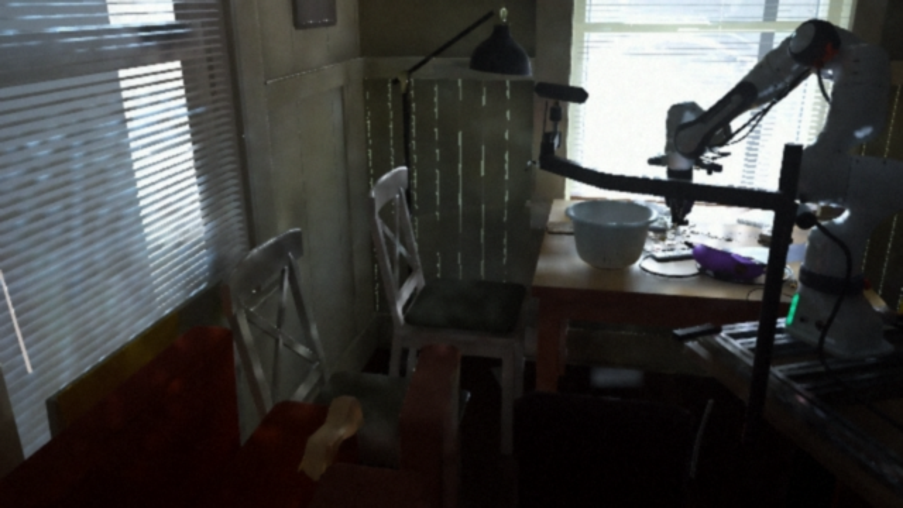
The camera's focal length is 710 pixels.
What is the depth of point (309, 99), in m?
2.35
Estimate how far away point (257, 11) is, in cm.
196.1
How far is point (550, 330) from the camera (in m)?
2.02
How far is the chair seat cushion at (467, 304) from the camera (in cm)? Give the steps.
True span ≈ 37.4 cm
Edges: (413, 300), (520, 309)
Span in pixels = sqrt((520 - 413)^2 + (309 - 300)^2) = 107 px
Distance from the camera = focal length * true span / span in pixels = 710 * 37.4 / 107 = 248.2 cm
